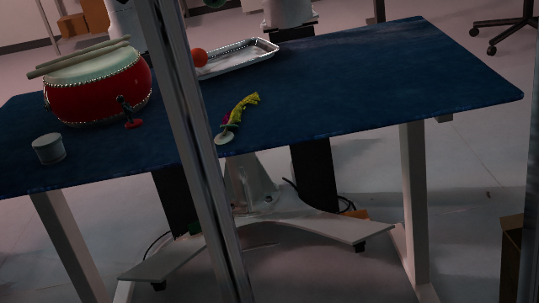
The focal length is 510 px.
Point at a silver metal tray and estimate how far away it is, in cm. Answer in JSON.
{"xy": [263, 50], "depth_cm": 142.5}
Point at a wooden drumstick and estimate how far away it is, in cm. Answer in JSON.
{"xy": [73, 60], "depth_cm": 116.5}
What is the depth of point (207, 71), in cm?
134.8
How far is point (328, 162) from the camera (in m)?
1.794
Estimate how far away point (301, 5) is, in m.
1.558
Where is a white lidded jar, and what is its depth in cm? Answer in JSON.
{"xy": [55, 157], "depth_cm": 102.7}
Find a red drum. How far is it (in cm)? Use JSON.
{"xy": [107, 76], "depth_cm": 111.4}
